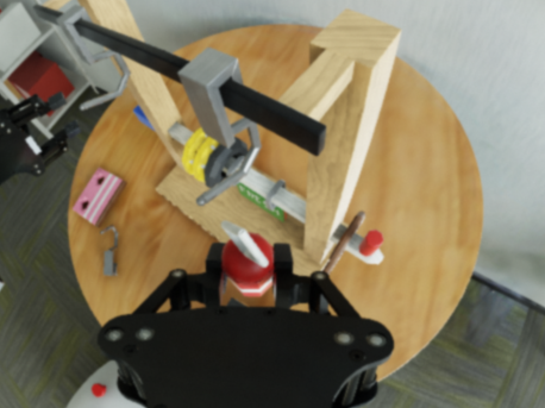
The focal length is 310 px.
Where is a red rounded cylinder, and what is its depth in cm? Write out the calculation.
Position in the image: (238, 252)
Endpoints: (221, 258), (273, 258)
Apparent size = 273 - 221 = 52 px
Real size ≈ 2.1 cm
Distance from the camera = focal length × real size / apparent size = 310 × 2.1 / 52 = 12.5 cm
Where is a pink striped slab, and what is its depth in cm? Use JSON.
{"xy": [105, 196], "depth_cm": 38.8}
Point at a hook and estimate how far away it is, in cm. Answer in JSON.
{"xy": [212, 120], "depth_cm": 9.3}
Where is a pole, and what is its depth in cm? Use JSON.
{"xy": [283, 198], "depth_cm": 26.2}
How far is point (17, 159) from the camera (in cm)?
26.5
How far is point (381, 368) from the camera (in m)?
0.266
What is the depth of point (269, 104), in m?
0.077
